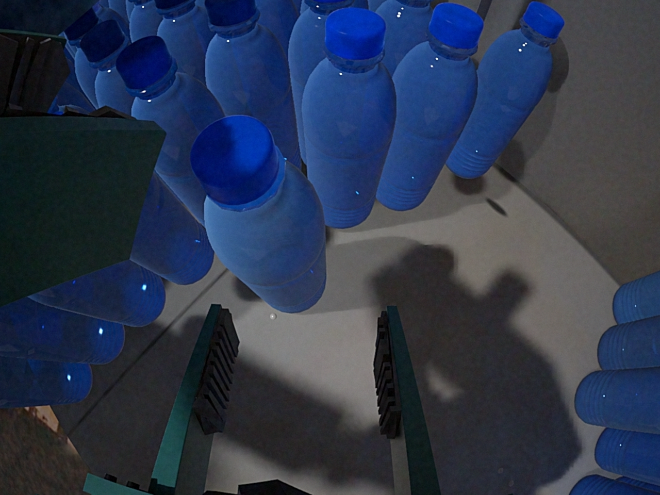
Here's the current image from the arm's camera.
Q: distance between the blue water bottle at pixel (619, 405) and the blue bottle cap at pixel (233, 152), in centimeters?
33.3 centimetres
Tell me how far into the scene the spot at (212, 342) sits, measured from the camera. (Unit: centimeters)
10.8 centimetres
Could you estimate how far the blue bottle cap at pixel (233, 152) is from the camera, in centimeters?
9.5 centimetres
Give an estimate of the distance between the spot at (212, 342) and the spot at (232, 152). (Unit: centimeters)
6.5 centimetres
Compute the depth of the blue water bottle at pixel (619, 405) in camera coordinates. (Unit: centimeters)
17.6 centimetres
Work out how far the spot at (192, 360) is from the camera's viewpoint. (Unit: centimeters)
10.1 centimetres
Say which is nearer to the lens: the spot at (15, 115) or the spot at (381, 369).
The spot at (15, 115)
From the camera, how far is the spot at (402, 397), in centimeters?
9.1 centimetres
